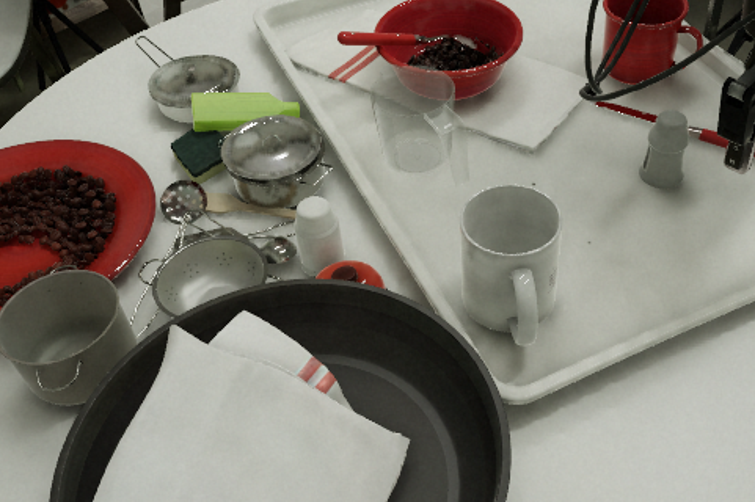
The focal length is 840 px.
Of the mug near column 504, row 231 and the white cloth near column 209, row 460, the camera is closer to the white cloth.
The longest visible dimension of the mug near column 504, row 231 is 123 mm.
The estimated width of the mug near column 504, row 231 is 79 mm.
